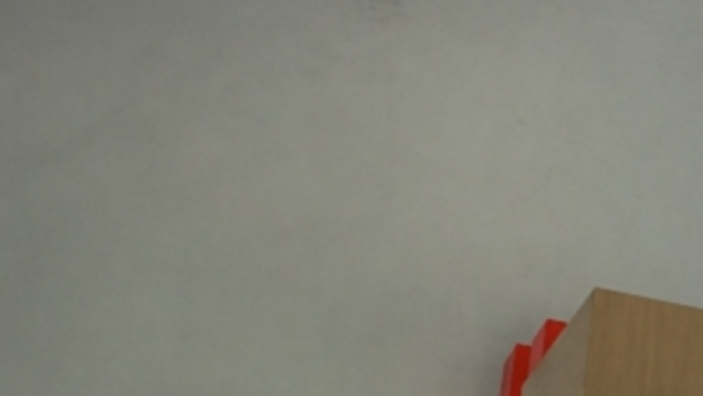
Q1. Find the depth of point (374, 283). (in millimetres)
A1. 246 mm.

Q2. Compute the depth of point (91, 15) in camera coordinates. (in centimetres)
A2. 27.3 cm.

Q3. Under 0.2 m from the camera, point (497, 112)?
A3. No.

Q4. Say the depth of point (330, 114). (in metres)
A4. 0.266 m.

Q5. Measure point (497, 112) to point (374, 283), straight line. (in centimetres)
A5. 5.6 cm.

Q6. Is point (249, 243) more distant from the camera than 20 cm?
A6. Yes.

